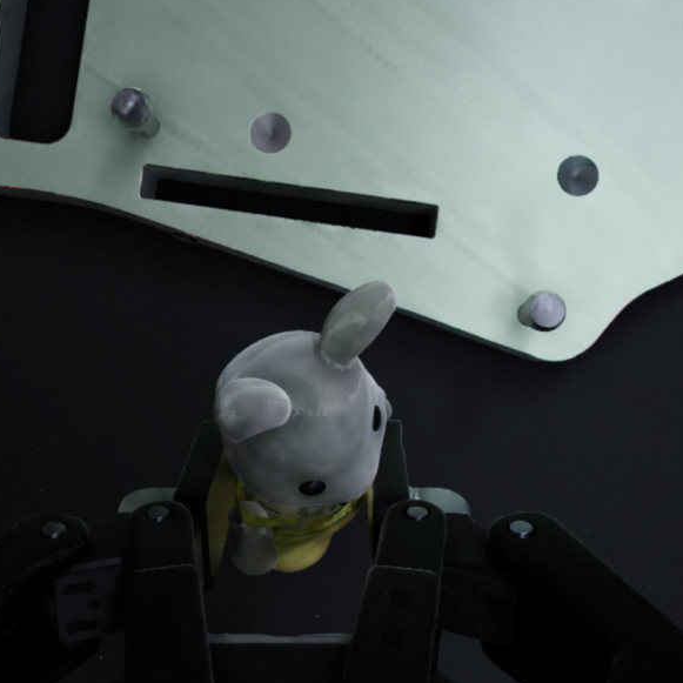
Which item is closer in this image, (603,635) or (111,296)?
(603,635)

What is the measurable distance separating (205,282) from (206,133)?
0.167 ft

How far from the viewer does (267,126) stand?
0.283m

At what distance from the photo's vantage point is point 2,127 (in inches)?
11.67

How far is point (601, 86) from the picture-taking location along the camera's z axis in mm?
281

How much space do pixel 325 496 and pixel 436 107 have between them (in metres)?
0.161

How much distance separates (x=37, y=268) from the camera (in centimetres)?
30.2

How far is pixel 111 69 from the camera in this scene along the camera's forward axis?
0.922 ft

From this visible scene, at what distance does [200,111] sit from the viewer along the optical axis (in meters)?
0.281

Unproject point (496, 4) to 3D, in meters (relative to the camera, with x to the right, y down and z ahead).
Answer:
(0.050, -0.108, 0.281)

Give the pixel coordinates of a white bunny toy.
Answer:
[288, 429]

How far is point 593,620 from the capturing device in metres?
0.137

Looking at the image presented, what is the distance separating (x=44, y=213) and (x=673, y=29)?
0.216 m

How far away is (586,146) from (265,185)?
0.104 metres

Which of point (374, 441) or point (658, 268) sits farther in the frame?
point (658, 268)

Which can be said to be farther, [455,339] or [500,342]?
[455,339]

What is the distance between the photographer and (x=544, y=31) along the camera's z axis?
11.08 inches

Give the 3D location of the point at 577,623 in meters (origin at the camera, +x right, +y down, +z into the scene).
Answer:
(0.037, 0.045, 0.141)
